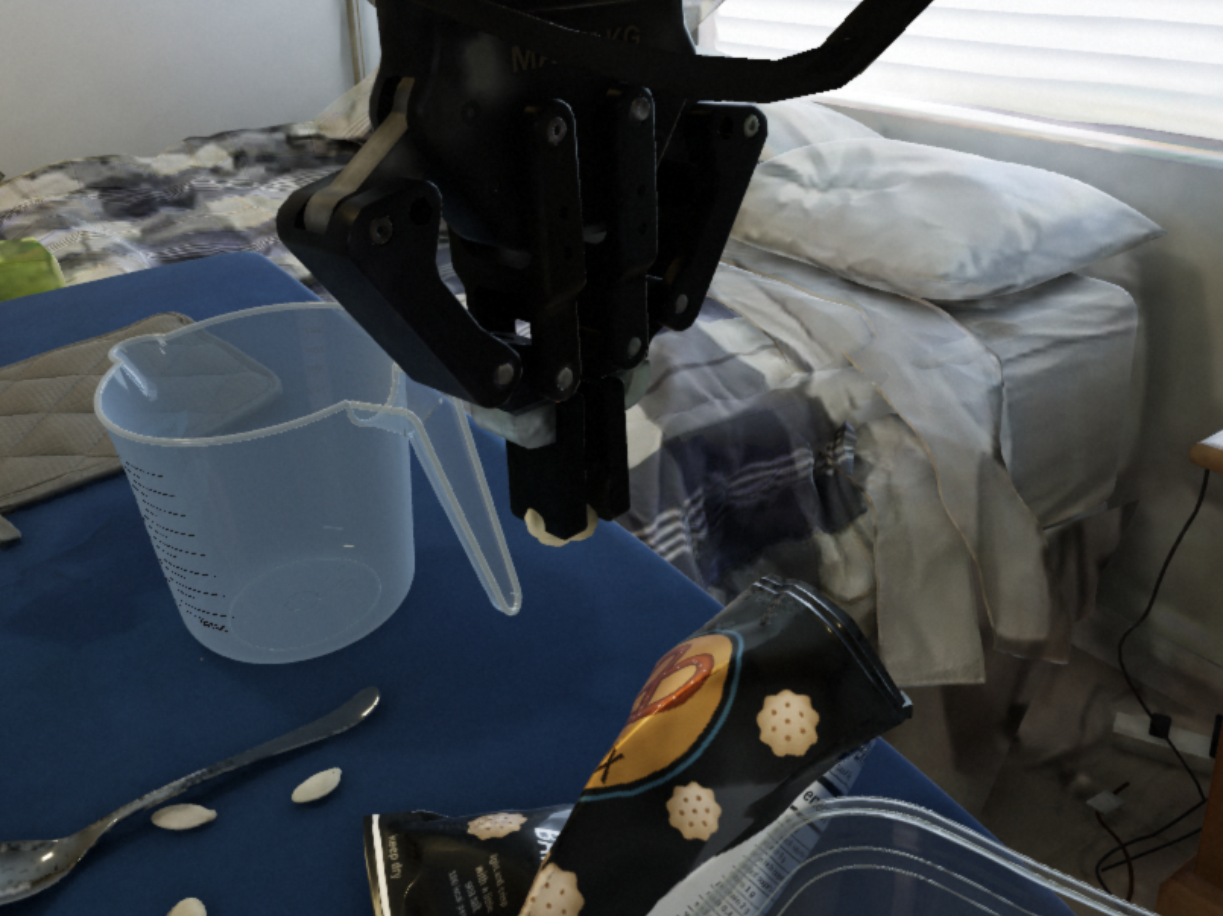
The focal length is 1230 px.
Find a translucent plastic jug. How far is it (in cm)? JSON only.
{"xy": [298, 559], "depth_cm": 48.2}
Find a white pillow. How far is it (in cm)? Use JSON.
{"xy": [935, 199], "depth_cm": 147.2}
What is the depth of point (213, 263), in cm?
108.5
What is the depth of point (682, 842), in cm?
32.4
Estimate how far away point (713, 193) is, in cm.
30.2
